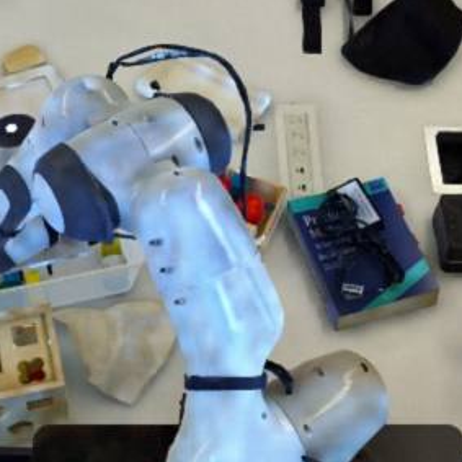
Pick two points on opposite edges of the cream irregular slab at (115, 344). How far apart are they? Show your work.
True span ≈ 15.3 cm
Endpoints: (112, 307), (122, 401)
Span in pixels = √((122 − 112)² + (401 − 307)²) = 95 px
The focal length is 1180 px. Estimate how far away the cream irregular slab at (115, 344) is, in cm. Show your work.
Distance from the camera = focal length × true span ÷ span in pixels = 1180 × 15.3 ÷ 95 = 190.0 cm
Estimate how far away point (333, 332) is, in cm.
193.0
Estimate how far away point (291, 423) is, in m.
1.187
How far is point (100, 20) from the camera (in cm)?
230.9
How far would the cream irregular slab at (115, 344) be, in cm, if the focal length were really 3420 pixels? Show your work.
Distance from the camera = focal length × true span ÷ span in pixels = 3420 × 15.3 ÷ 95 = 550.8 cm
